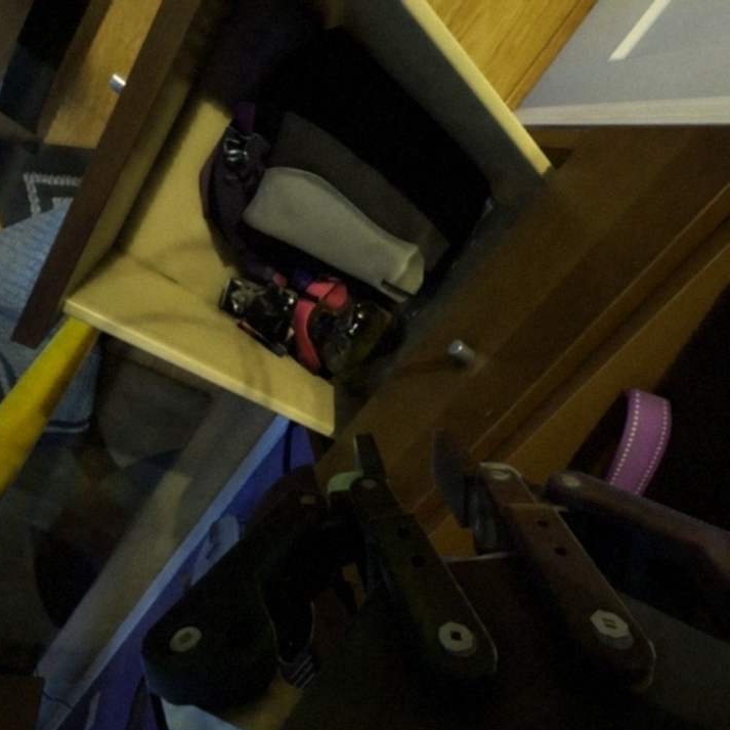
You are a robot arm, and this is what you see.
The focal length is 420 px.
1. Tell me the sideways distance I'd have to cover to line up with the purple dog collar at (652,428).
right by 156 mm
2. Compared with the jaws, is the red collar at (336,297) on the left or the right?
left
3. How far are the pincers' tips from point (580,132)?
325 mm
4. What distance is the pouch at (372,184) from the robot's fingertips?
310 mm
5. What is the Euclidean distance from the gripper fingertips to point (519,300)?
173 mm
6. side-to-side offset of point (537,294) from fingertips
right by 110 mm
7. How far forward is the purple dog collar at (652,428), measured from the fingertips along where the gripper points?
59 mm
